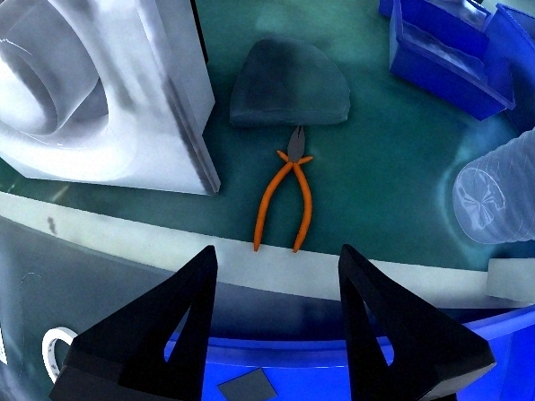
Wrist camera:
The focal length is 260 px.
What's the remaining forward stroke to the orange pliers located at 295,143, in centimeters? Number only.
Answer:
12
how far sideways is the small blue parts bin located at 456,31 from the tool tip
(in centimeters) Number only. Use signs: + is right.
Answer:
+20
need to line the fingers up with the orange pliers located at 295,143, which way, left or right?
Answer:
right
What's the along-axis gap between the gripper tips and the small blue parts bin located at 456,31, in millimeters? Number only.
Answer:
191
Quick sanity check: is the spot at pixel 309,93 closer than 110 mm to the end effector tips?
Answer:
no
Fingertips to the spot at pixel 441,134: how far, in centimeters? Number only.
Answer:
21
